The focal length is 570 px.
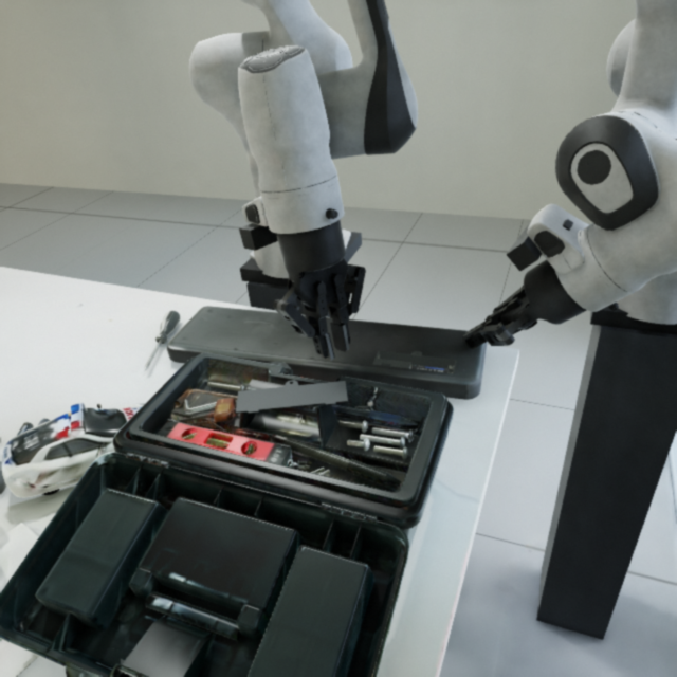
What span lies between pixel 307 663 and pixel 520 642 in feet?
3.446

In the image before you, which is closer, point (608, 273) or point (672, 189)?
point (672, 189)

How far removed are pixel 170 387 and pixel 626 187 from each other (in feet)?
1.667

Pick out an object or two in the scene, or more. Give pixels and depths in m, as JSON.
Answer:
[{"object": "long black rod", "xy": [298, 447], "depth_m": 0.549}, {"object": "dark grey rectangular plate", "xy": [330, 395], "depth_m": 0.551}, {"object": "blue pen", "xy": [358, 414], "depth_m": 0.585}]

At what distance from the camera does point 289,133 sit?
0.565 meters

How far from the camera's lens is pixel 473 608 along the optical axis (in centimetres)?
132.9

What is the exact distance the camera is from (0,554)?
584 mm

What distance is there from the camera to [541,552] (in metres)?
1.439

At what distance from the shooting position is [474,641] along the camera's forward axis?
4.152 feet

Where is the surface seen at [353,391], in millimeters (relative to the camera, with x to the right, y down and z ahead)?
(16, 57, 608)

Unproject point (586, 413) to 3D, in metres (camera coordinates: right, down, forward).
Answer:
(0.414, 0.125, 0.944)

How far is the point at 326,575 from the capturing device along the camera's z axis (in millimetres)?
447

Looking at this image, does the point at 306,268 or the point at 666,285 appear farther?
the point at 666,285

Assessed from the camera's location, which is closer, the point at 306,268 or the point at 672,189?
the point at 672,189

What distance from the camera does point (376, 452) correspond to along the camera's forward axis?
545mm

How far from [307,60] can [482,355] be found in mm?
428

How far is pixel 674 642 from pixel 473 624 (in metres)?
0.428

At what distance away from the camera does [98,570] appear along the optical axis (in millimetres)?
478
